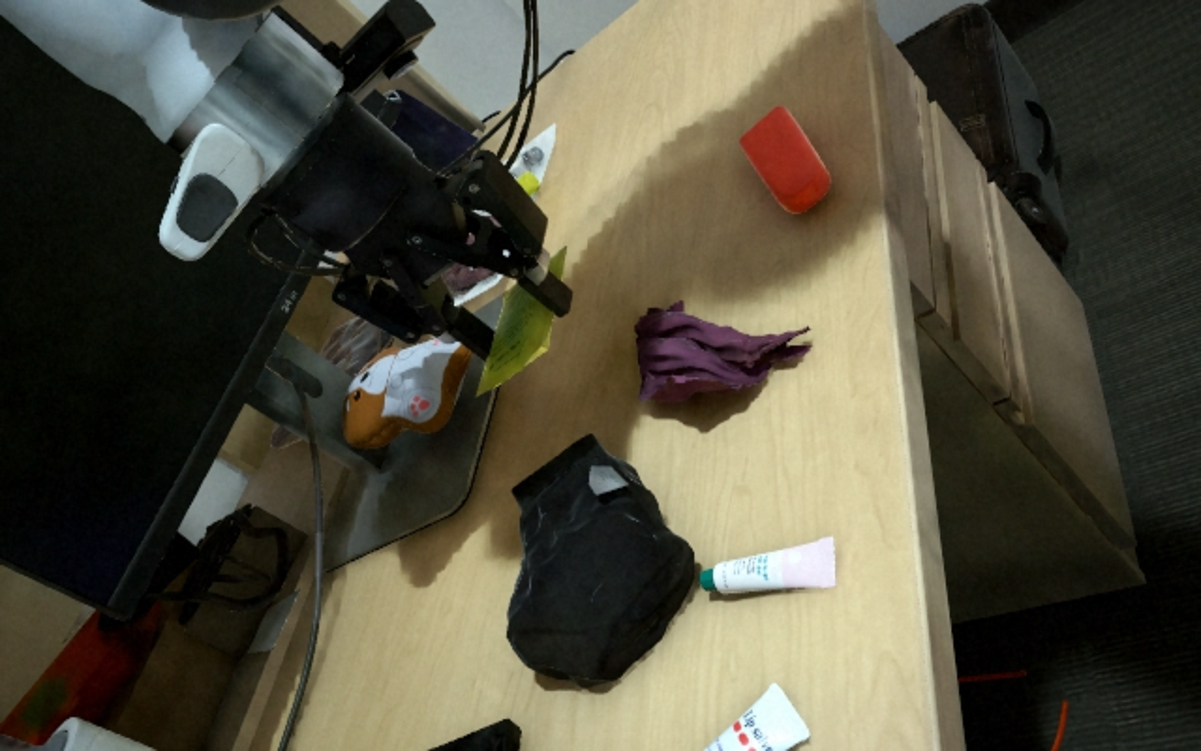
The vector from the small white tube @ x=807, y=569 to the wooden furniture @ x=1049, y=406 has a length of 671 mm.
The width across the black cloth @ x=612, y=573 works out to 104 mm.
